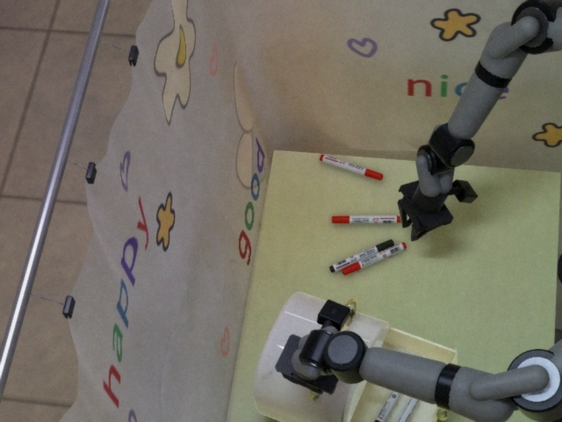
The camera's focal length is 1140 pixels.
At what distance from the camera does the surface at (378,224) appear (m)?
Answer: 2.32m
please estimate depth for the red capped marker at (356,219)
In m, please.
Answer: 2.31m
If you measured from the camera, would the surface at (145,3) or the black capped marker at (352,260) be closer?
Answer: The black capped marker at (352,260)
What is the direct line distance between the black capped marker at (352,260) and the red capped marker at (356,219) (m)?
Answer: 0.09m
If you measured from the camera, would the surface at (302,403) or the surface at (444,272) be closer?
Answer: The surface at (302,403)
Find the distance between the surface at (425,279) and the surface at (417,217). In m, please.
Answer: 0.17m
